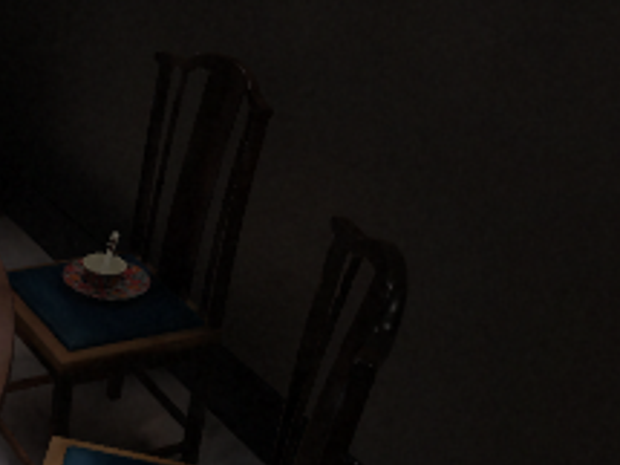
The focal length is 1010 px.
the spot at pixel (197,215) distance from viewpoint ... 2.39 metres
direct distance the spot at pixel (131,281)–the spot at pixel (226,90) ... 0.52 metres
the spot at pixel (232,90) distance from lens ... 2.32 metres
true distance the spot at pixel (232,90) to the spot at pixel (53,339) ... 0.70 metres
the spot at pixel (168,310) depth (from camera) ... 2.35 metres
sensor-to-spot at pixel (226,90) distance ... 2.33 metres
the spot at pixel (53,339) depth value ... 2.16 metres
